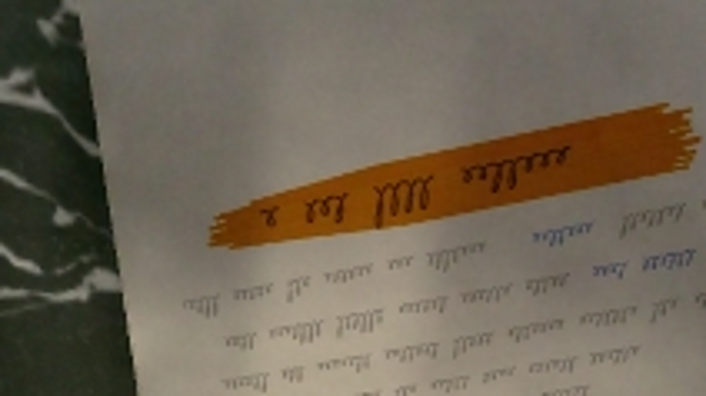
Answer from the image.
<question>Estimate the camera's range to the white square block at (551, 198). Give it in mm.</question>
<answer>139 millimeters</answer>
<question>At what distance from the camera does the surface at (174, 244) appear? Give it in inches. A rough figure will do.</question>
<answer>6 inches</answer>
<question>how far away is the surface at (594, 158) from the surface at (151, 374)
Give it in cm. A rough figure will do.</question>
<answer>6 centimeters</answer>
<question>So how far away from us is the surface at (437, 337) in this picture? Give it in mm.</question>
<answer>152 millimeters</answer>
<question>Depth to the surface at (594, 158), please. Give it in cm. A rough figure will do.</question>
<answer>14 centimeters</answer>
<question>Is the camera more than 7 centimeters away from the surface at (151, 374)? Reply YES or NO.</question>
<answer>YES</answer>
